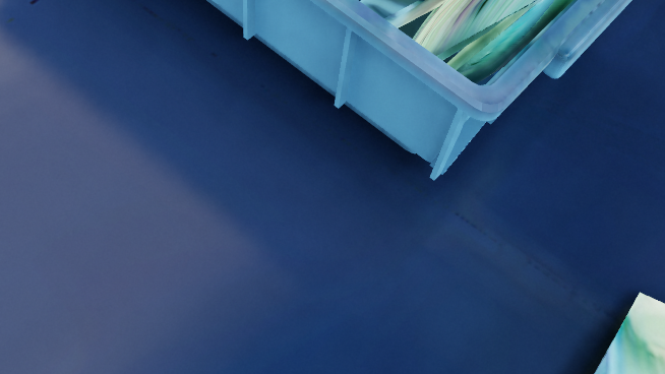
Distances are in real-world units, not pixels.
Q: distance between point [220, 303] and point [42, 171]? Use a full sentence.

The straight-line distance between point [220, 303] and point [42, 171] is 1.9 inches.

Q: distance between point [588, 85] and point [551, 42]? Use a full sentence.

The straight-line distance between point [588, 85] and point [551, 42] is 2.7 inches.

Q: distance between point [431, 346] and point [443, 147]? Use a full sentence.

The straight-line distance between point [431, 346] and point [443, 147] is 1.6 inches.

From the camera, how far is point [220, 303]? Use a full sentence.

Point [220, 303] sits 7.5 inches from the camera.

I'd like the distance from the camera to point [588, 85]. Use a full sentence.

Measured from the camera, point [588, 85] is 9.7 inches away.

